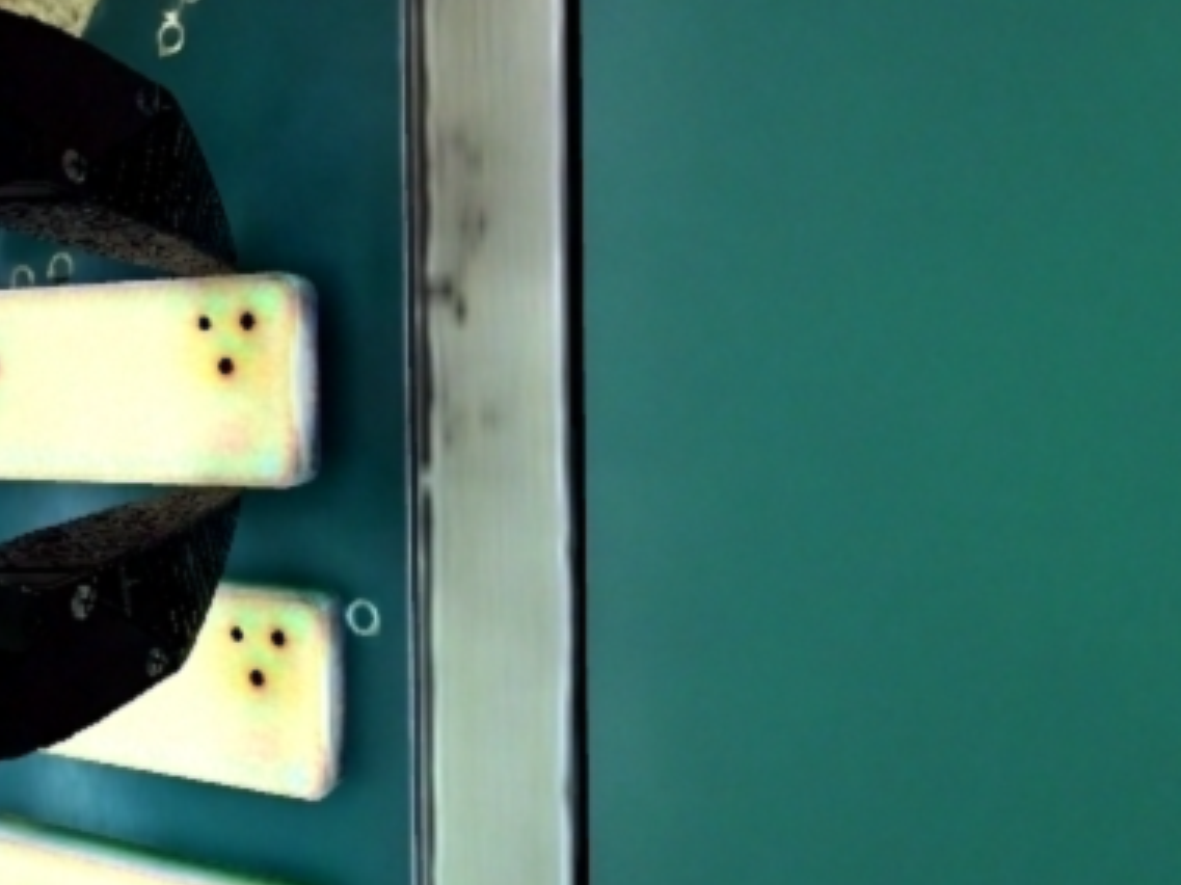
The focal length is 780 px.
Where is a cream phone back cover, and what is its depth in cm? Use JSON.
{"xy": [200, 406], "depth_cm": 18.4}
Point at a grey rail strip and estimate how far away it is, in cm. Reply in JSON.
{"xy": [475, 877], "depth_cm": 18.1}
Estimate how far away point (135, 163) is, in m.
0.137
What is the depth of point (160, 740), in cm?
19.8
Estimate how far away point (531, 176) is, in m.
0.174
